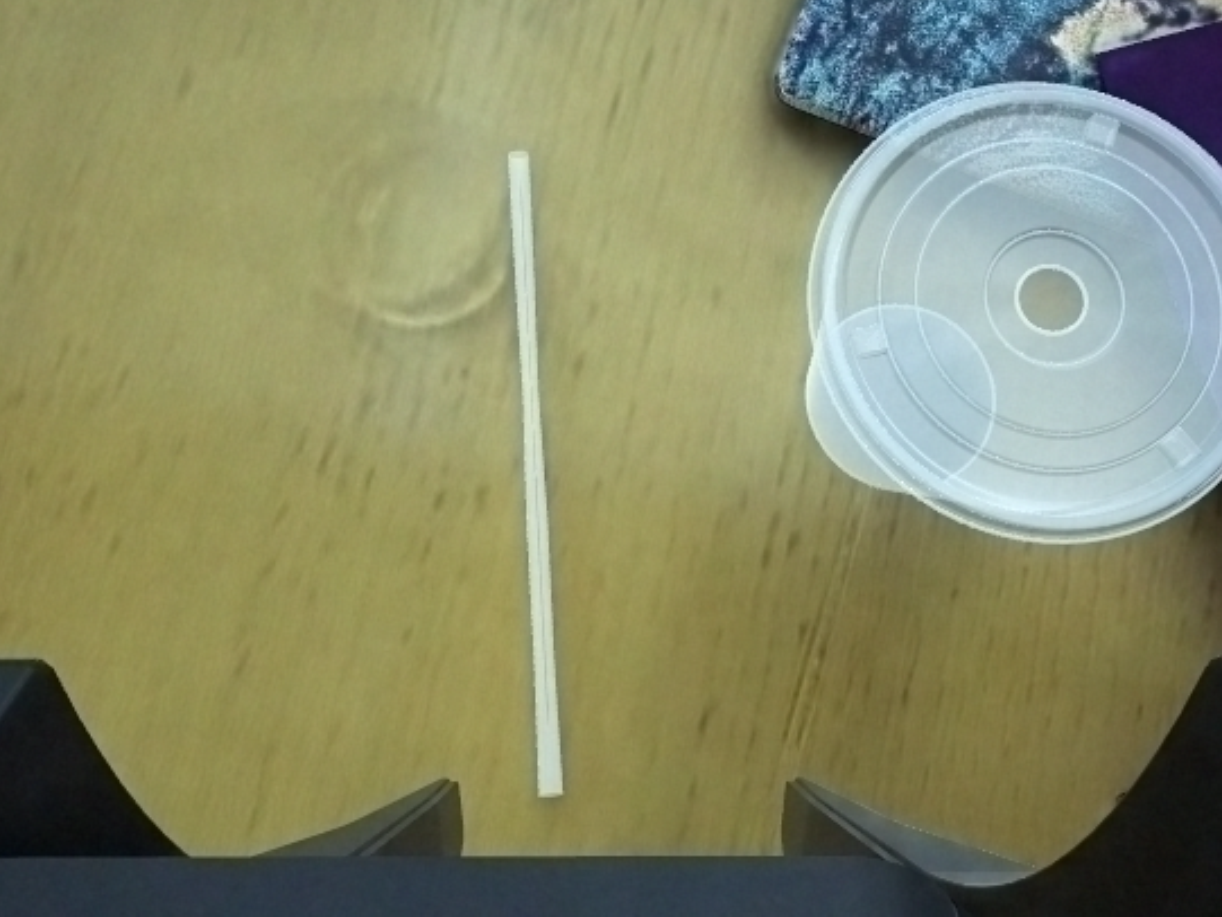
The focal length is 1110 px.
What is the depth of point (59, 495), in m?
0.341
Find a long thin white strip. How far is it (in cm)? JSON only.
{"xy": [543, 579], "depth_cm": 33.0}
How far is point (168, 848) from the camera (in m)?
0.065
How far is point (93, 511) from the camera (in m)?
0.340
